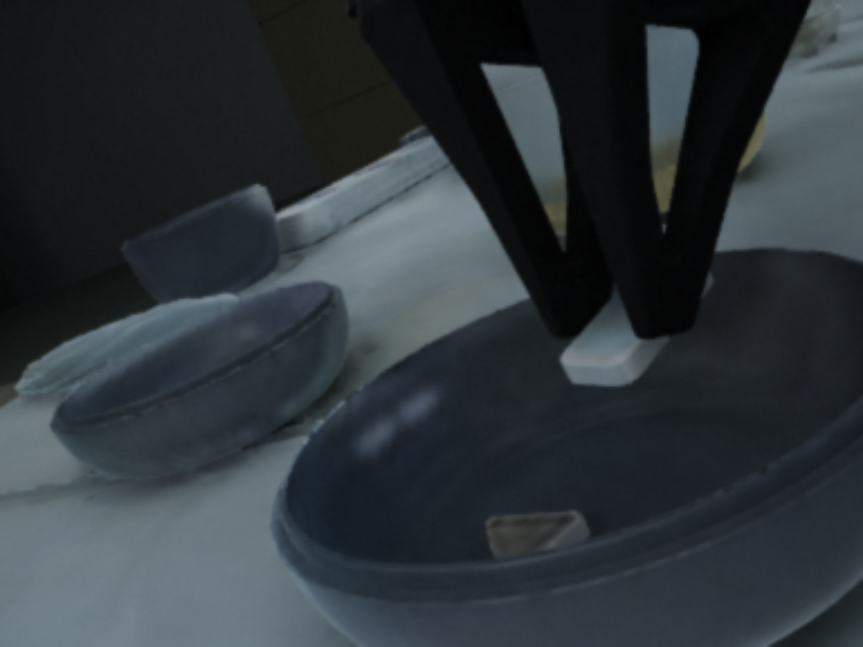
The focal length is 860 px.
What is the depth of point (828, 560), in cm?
12.7
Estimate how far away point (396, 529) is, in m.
0.22
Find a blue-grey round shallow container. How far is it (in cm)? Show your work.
Pixel: (243, 392)
Edges: (73, 455), (348, 318)
Size in pixels = √((348 − 73)² + (455 − 318)²) = 307 px
Actual size ≈ 12.6 cm
Distance = focal length × actual size ÷ size in pixels = 860 × 12.6 ÷ 307 = 35.3 cm
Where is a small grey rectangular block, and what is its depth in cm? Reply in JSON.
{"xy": [614, 338], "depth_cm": 16.9}
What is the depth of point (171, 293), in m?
0.75
